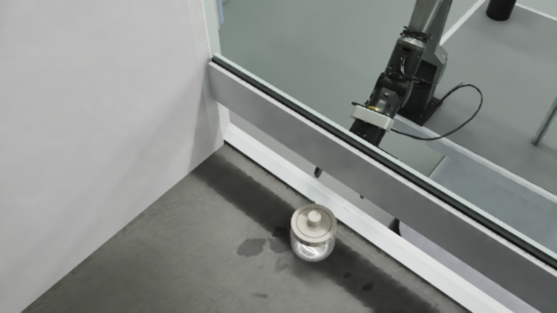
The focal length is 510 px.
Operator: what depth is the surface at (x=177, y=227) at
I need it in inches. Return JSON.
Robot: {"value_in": 38.2}
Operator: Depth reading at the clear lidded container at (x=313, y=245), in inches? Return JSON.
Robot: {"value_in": 33.8}
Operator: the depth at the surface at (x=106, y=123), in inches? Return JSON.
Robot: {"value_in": 31.4}
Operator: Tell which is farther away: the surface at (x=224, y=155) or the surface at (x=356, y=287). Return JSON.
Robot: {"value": "surface at (x=224, y=155)"}
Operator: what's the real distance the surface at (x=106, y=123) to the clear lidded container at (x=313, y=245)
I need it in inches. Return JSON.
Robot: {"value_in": 15.4}
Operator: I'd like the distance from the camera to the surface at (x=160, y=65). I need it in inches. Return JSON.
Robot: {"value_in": 32.6}
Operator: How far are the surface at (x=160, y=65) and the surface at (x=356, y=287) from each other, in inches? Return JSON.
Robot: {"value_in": 19.8}
